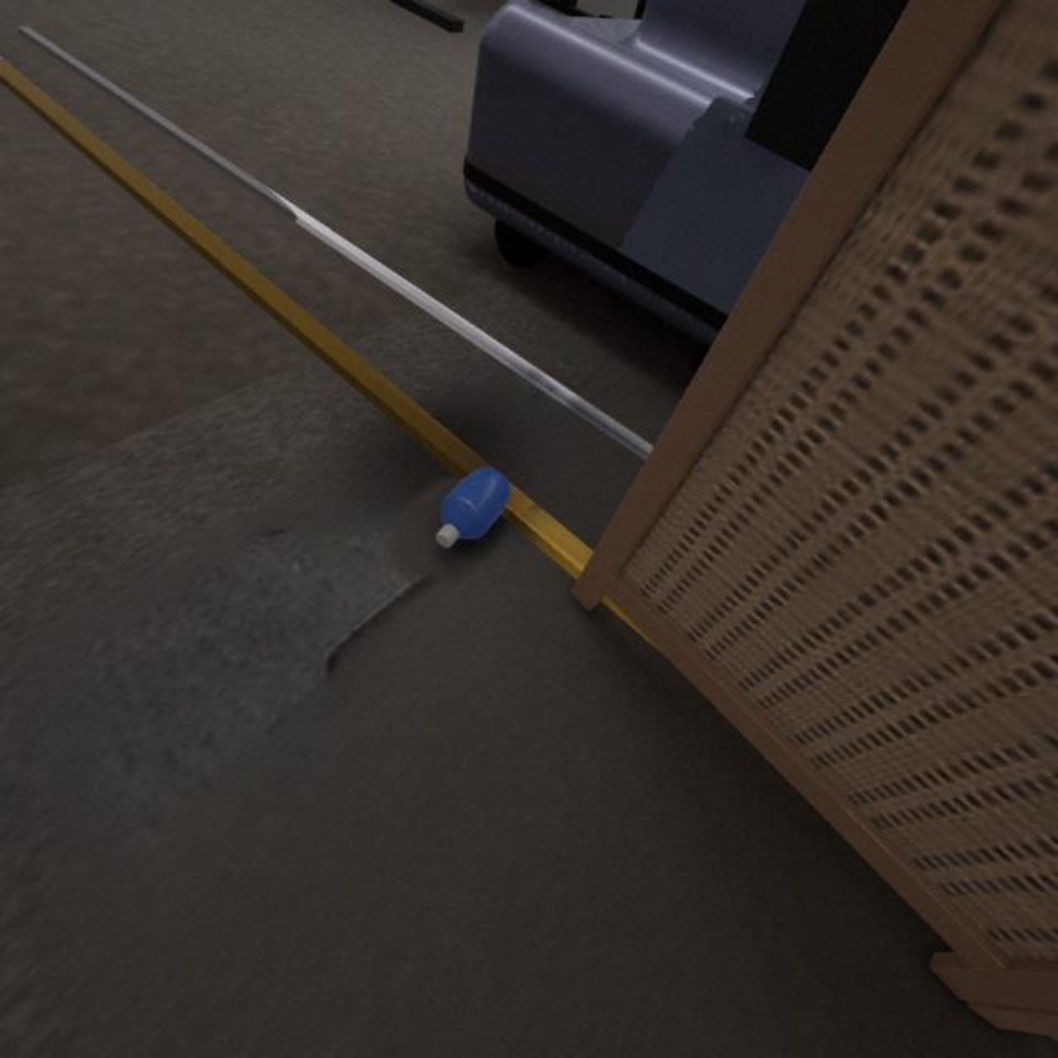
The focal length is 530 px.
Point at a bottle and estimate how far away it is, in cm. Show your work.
Pixel: (467, 505)
Opposite edges: (440, 543), (502, 474)
Span in the image = √((502 - 440)² + (543 - 474)²) = 93 px
Physical span ≈ 11.6 cm
Depth = focal length × physical span / span in the image = 530 × 11.6 / 93 = 66.1 cm
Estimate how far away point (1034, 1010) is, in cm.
42.9
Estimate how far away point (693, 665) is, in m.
0.54
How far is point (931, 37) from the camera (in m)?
0.24
